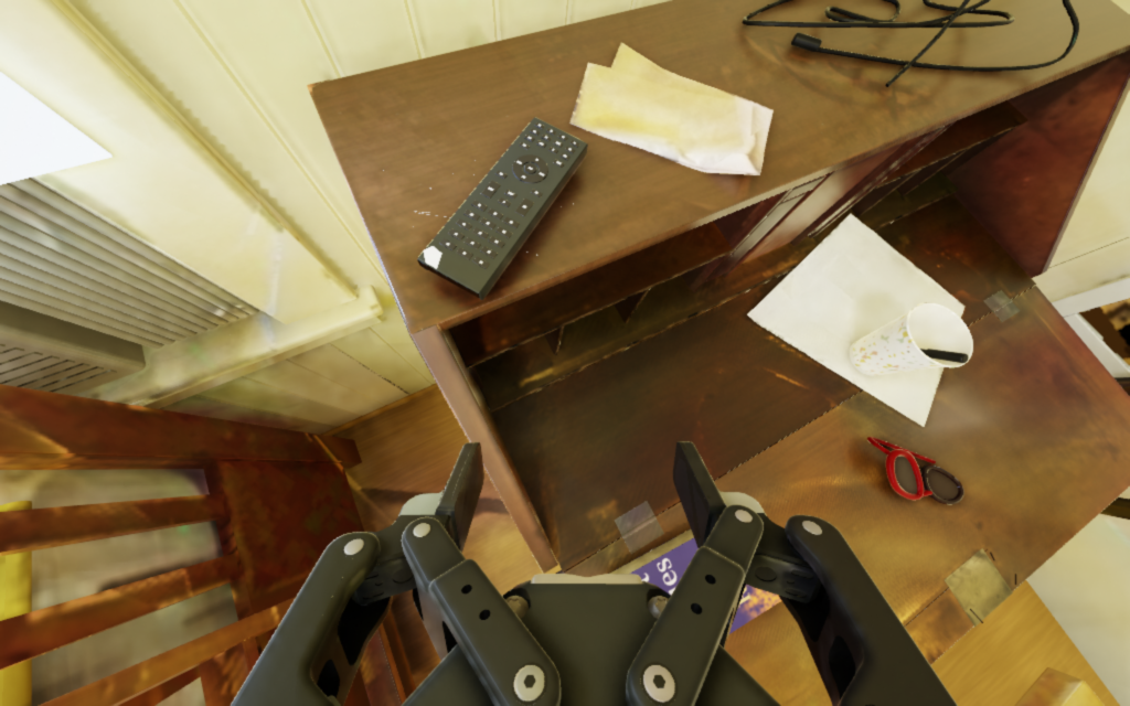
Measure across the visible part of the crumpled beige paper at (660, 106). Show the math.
Actual span ~ 18.3 cm
Edges: (582, 79), (765, 144)
Span in the image = sqrt((765 - 582)**2 + (144 - 79)**2) = 194 px
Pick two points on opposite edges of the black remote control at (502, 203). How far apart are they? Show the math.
Actual span ~ 5.3 cm
Edges: (476, 185), (535, 227)
Span in the image = sqrt((535 - 476)**2 + (227 - 185)**2) = 72 px
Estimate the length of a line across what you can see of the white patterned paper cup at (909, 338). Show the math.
Actual span ~ 8.1 cm
Edges: (907, 312), (913, 370)
Span in the image = sqrt((913 - 907)**2 + (370 - 312)**2) = 58 px
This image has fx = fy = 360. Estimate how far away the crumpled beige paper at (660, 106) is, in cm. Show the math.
Distance = focal length * actual span / span in the image = 360 * 18.3 / 194 = 34.0 cm
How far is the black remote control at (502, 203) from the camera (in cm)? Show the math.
Distance = focal length * actual span / span in the image = 360 * 5.3 / 72 = 26.5 cm
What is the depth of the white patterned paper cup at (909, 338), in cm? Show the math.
Distance = focal length * actual span / span in the image = 360 * 8.1 / 58 = 50.3 cm
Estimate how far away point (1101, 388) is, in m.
0.593
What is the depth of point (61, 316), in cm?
45.4
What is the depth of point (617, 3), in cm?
41.2
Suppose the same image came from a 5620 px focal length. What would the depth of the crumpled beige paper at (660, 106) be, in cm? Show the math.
Distance = focal length * actual span / span in the image = 5620 * 18.3 / 194 = 530.1 cm
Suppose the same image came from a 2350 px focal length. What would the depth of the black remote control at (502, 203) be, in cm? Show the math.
Distance = focal length * actual span / span in the image = 2350 * 5.3 / 72 = 173.0 cm
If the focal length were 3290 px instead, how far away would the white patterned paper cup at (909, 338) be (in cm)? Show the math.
Distance = focal length * actual span / span in the image = 3290 * 8.1 / 58 = 459.5 cm
